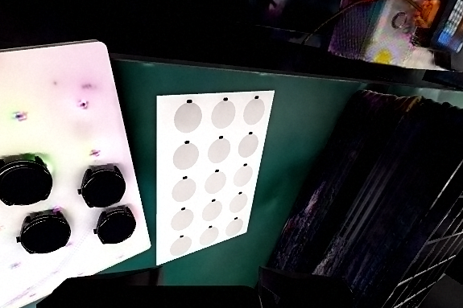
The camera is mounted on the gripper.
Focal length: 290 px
To line the gripper up with the black round watch case at pixel column 34, row 182, it should move 14.5 centimetres left and 4.8 centimetres up.
The horizontal and vertical correction to target the white board at pixel column 168, row 134 is 5.0 centimetres left and 8.6 centimetres up.
The fingertips would come level with the black round watch case at pixel column 34, row 182 after a forward move of 6.7 centimetres.
You point straight at the surface at column 25, row 80 after moving 13.6 centimetres left and 12.5 centimetres up.
Relative to the fingertips, the closer of the surface at column 14, row 141 and the surface at column 278, row 116 is the surface at column 14, row 141.
